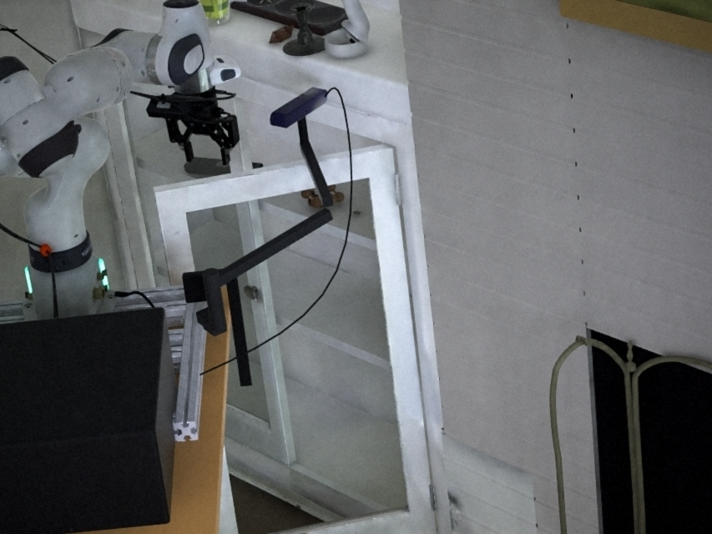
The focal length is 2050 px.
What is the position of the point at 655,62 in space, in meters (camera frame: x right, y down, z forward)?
(0.511, -0.348, 3.508)

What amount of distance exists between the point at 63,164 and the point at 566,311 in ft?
3.415

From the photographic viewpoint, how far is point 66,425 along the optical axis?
3.310m

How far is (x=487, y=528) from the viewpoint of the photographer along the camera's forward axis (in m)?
4.414

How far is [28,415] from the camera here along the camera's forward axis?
3349mm

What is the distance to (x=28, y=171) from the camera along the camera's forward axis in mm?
3471

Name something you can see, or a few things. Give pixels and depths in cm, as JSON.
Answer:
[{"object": "candlestick", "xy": [309, 45], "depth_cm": 422.8}, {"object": "white hand controller", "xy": [352, 32], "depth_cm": 416.3}, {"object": "curved beige tubing", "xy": [638, 519], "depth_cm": 402.8}]

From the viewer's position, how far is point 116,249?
16.513 feet

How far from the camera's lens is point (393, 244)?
4.220 m

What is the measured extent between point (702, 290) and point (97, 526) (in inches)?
45.11

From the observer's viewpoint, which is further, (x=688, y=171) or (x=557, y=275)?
(x=557, y=275)

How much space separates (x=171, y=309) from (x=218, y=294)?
7.10 inches

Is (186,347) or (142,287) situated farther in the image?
(142,287)

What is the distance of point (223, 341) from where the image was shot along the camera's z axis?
153.48 inches

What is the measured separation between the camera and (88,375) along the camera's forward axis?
344.6 centimetres

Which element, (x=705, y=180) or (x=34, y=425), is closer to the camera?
(x=34, y=425)

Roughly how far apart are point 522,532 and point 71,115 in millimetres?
1439

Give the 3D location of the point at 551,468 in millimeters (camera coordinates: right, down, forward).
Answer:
(396, 408, 4168)
